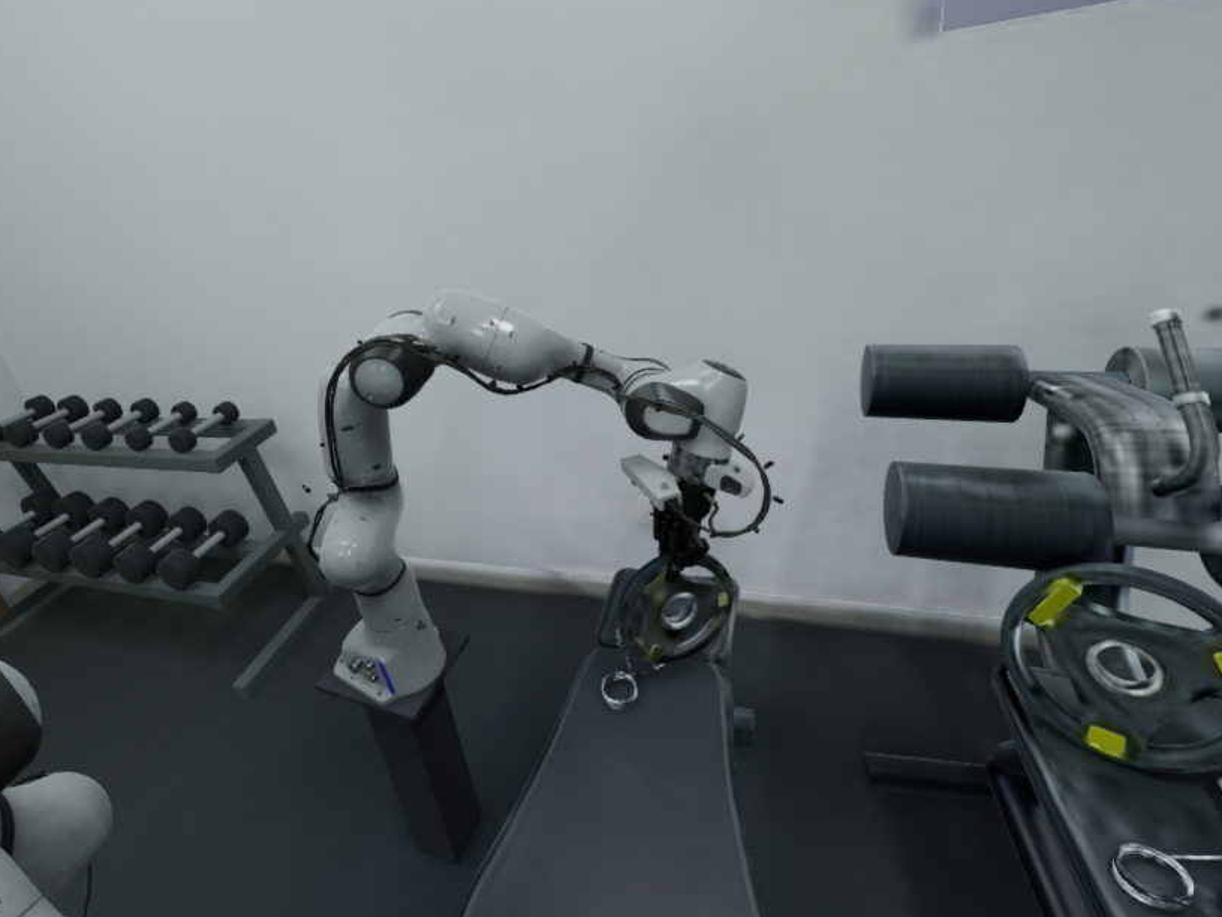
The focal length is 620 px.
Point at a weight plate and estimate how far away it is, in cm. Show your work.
Position in the image: (701, 597)
Endpoints: (630, 650), (718, 562)
Size in pixels = √((718 - 630)² + (650 - 562)²) = 124 px
Physical size ≈ 20.5 cm
Distance from the camera = focal length · physical size / size in pixels = 620 · 20.5 / 124 = 102.5 cm
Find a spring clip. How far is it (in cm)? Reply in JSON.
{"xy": [1125, 883], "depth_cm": 68.3}
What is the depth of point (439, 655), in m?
1.186
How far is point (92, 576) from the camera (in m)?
1.930
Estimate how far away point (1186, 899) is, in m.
0.652
